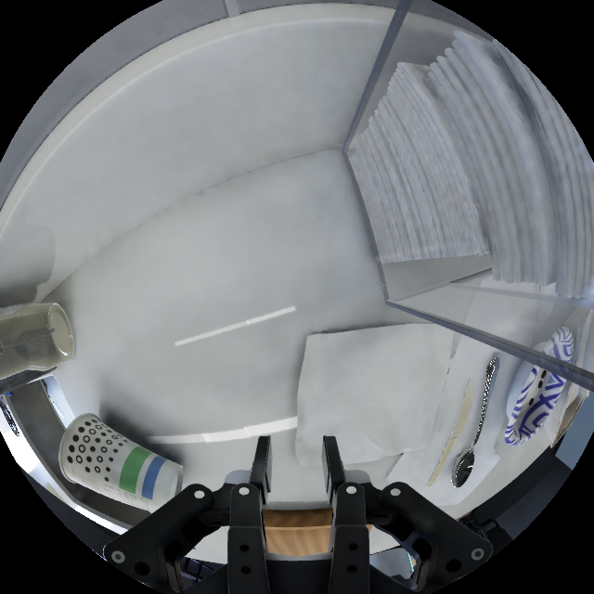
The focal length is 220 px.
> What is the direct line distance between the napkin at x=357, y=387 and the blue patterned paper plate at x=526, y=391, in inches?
Roughly 6.9 in in a straight line.
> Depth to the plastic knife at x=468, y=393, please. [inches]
Estimated at 5.9 in.
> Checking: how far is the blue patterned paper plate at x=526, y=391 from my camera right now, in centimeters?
11.6 cm or so.
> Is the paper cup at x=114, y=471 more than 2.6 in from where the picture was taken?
yes
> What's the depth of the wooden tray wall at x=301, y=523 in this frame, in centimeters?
The wooden tray wall at x=301, y=523 sits about 15.0 cm away.
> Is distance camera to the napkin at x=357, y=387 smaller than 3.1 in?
no
